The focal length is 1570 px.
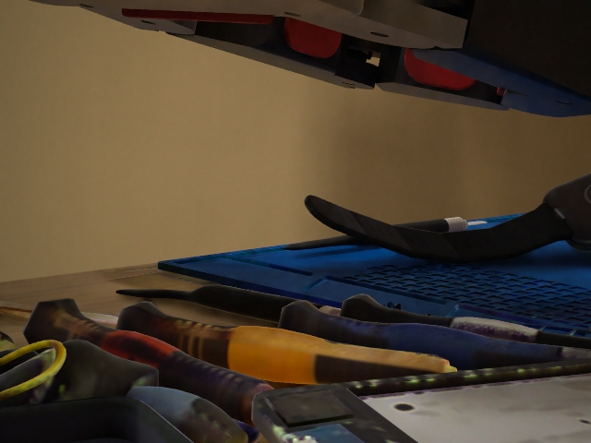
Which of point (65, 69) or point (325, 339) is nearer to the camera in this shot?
point (325, 339)

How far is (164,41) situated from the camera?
1.606 m

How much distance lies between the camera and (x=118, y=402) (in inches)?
13.68

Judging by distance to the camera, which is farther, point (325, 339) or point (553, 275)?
point (553, 275)

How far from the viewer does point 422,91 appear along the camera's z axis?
618 mm

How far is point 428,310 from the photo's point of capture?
52.4 centimetres

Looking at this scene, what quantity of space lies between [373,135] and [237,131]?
0.183 meters

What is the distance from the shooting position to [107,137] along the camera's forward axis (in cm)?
169.0

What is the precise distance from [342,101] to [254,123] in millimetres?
121

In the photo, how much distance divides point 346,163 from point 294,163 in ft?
0.229

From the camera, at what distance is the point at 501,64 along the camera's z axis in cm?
49.6

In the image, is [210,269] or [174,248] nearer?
[210,269]

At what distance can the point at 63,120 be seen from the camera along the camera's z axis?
174.6 cm

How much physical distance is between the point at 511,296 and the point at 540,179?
729 millimetres

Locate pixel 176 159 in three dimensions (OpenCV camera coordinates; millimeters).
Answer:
(-121, -64, 1608)

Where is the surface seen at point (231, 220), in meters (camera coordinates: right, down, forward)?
(-0.063, -0.001, 1.554)

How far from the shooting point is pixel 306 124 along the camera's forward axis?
4.808ft

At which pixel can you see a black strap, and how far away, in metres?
(513, 234), 0.626 metres
